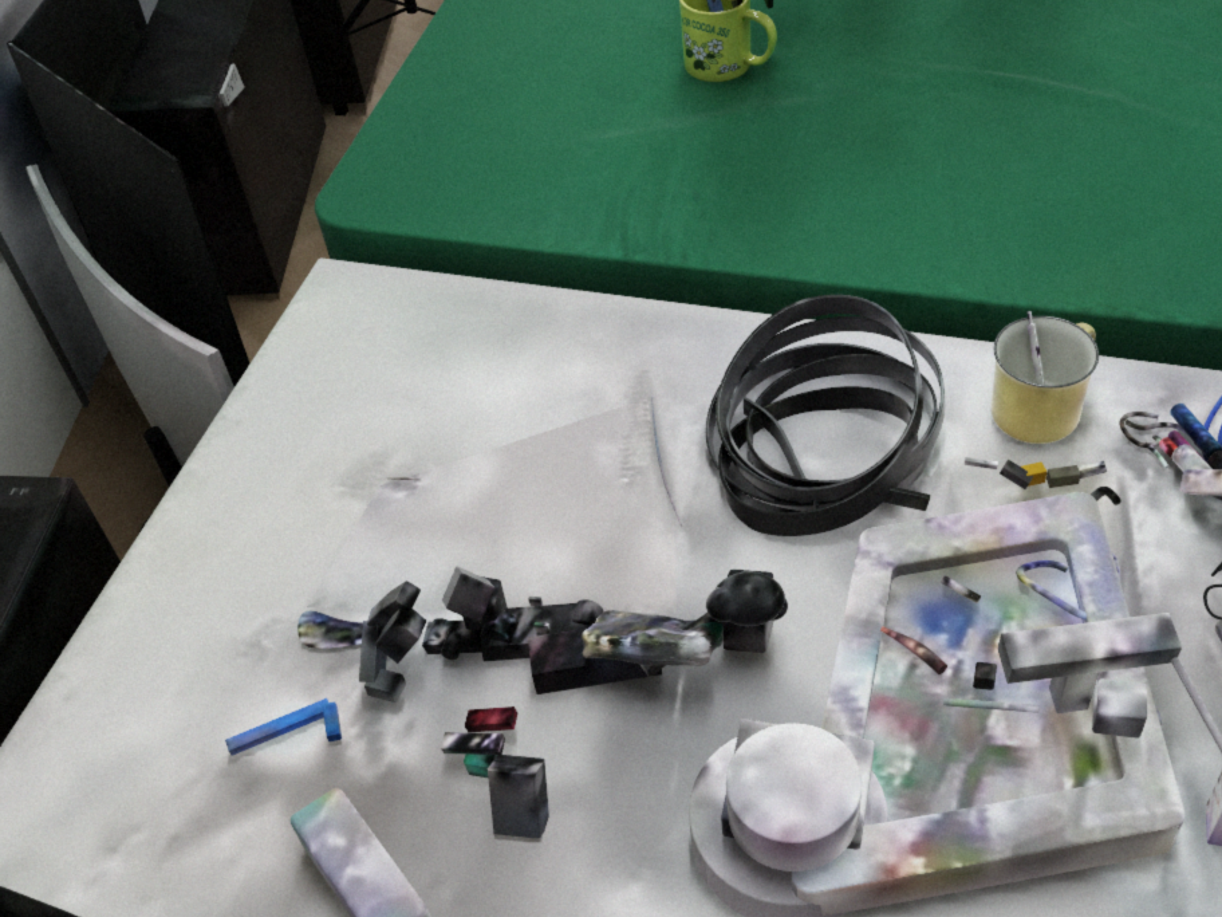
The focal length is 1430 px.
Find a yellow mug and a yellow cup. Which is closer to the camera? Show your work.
Yellow mug: at (1012, 402), depth ≈ 134.9 cm
Yellow cup: at (725, 40), depth ≈ 172.6 cm
Compare the depths: 134.9 < 172.6
Closer: yellow mug
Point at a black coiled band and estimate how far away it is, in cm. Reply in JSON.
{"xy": [840, 362], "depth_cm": 144.6}
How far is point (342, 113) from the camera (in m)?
3.060
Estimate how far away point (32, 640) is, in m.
1.665
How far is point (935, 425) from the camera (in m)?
1.331
